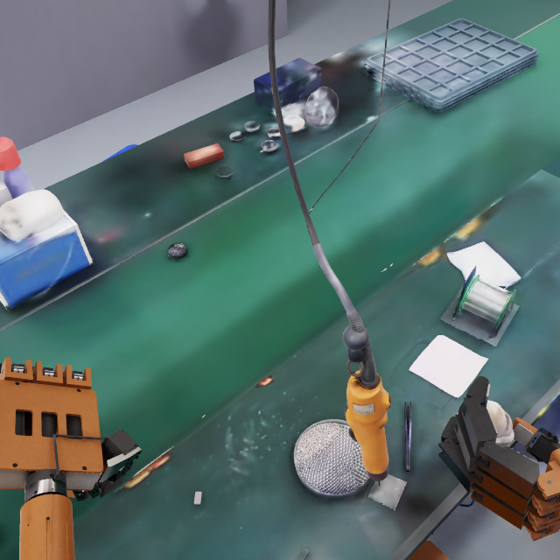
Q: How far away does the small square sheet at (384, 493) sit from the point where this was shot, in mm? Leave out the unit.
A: 794
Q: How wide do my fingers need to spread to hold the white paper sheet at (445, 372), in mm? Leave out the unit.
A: 88
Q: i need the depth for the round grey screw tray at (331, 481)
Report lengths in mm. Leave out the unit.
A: 803
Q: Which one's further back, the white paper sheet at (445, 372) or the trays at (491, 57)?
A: trays
